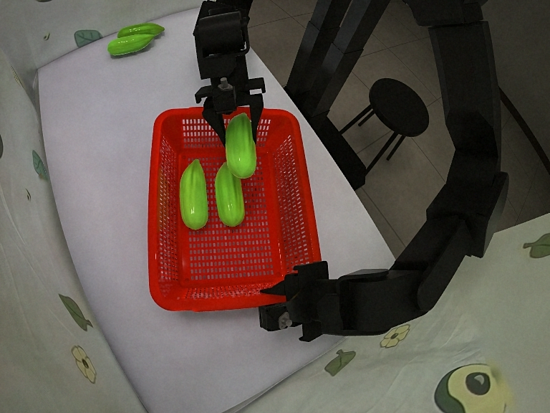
<question>is the green elongated vegetable at column 197, row 219 further away than 700 millimetres from cam
(yes/no)</question>
<answer>no</answer>
<question>From this vantage point, how far off is the stool at column 399, row 107?</question>
<answer>about 1129 millimetres</answer>
<question>What's the camera depth reading for the red plastic basket at column 278, row 128?</question>
<answer>about 545 millimetres</answer>
<question>Which one is deeper in the image, the surface at column 272, row 175 or the surface at column 468, row 51?</question>
<answer>the surface at column 272, row 175</answer>
